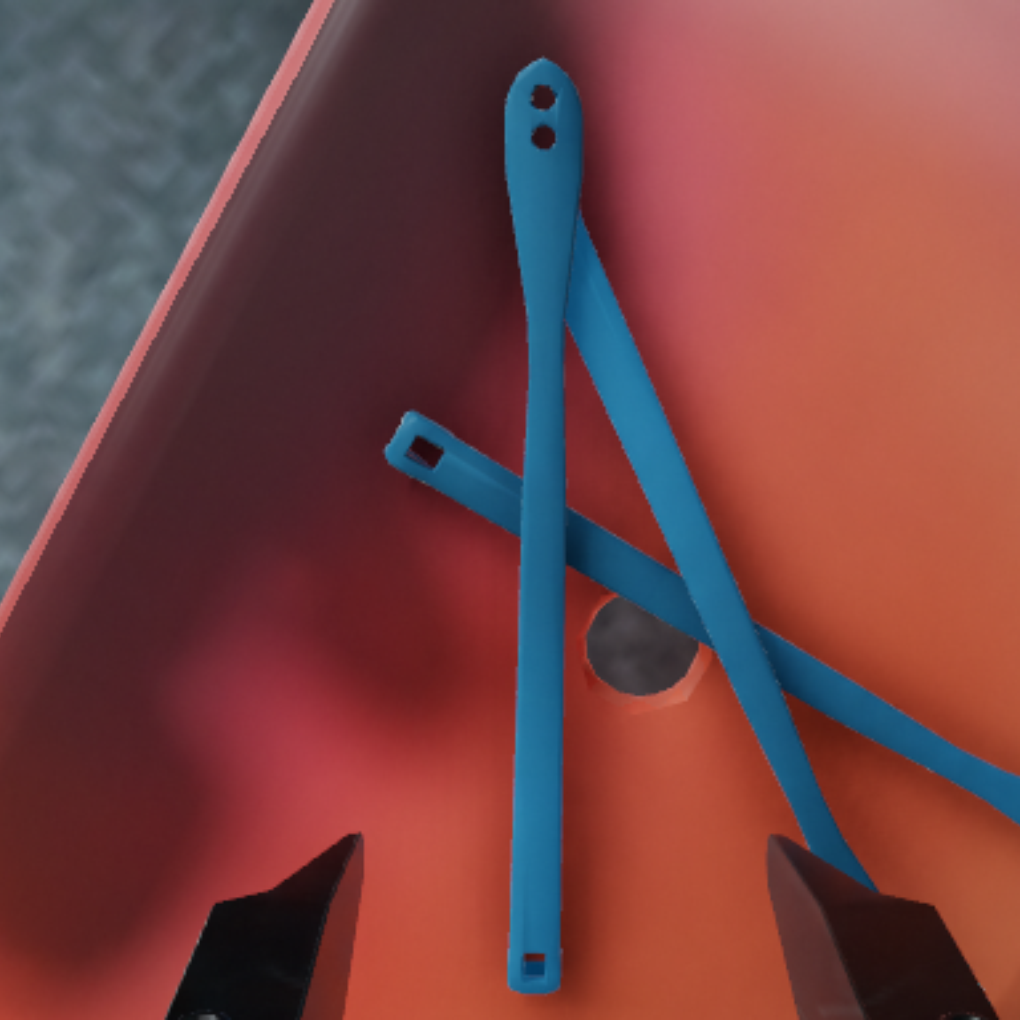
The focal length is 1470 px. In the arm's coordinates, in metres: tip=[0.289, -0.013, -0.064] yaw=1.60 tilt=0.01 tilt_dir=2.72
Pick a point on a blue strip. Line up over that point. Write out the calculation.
Blue strip: pixel (535, 787)
Spot straight below the gripper: (557, 766)
Gap right in the picture ≈ -0.003 m
Gap up in the picture ≈ -0.003 m
Picture right, in the arm's axes = (cos(yaw), sin(yaw)) = (cos(1.60), sin(1.60)) = (-0.029, 1.000)
Picture up, in the arm's axes = (-sin(yaw), cos(yaw)) = (-1.000, -0.029)
Move = gap right × picture right + gap up × picture up = -0.003 × (-0.029, 1.000) + (-0.003) × (-1.000, -0.029) = (0.003, -0.003) m
Target = tip + move = (0.289, -0.013) + (0.003, -0.003) = (0.292, -0.016) m
Length of the move = √(0.003² + (-0.003)²) = 0.004 m
Lined up to begin with (within 0.02 m)? 0.004 < 0.02, so yes
